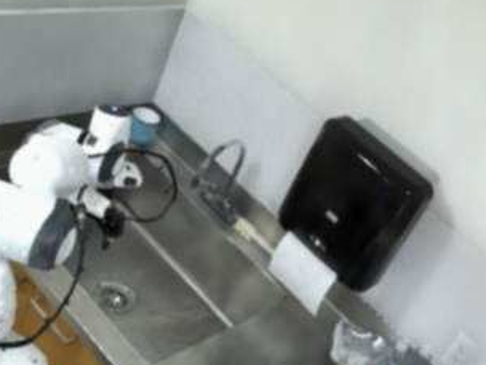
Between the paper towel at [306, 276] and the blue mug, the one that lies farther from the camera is the blue mug.
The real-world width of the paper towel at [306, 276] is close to nineteen centimetres.
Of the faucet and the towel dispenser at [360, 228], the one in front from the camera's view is the towel dispenser.
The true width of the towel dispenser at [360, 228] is thirty-four centimetres.
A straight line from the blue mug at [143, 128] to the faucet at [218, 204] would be thirty-seven centimetres long.
